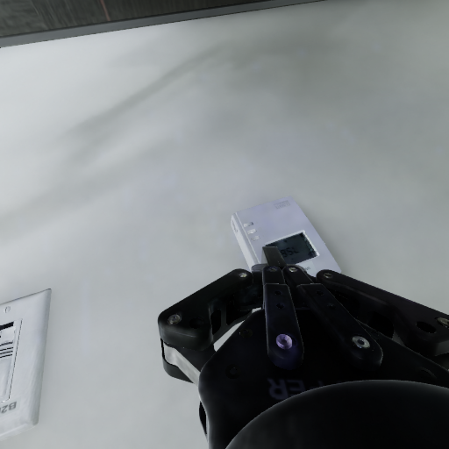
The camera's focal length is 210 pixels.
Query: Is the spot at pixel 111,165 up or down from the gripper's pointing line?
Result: up
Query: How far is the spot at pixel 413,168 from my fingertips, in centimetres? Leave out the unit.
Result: 31.0
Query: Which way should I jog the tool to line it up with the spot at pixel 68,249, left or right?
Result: left
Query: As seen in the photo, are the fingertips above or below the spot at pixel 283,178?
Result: below
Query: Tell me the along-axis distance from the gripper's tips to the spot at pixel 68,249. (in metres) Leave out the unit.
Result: 0.075
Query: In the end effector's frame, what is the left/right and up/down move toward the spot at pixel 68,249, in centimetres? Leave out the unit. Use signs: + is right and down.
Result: -23.3, 2.9
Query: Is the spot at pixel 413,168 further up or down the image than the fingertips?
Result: up
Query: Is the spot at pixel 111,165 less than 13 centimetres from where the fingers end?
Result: no
